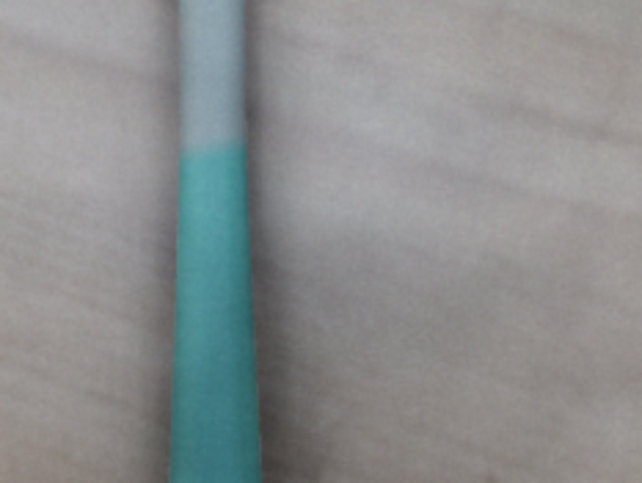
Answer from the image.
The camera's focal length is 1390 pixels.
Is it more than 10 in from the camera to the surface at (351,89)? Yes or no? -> no
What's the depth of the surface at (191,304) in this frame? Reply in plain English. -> 7.2 in.
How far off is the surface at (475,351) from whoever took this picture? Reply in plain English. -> Depth: 7.7 in.
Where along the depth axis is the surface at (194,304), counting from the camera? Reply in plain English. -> Estimated at 7.2 in.
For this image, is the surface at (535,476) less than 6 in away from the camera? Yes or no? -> no
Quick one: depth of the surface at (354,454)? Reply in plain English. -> 7.8 in.
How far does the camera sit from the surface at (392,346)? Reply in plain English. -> I'd estimate 7.7 in.
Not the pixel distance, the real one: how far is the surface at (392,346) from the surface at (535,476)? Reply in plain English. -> I get 1.1 in.
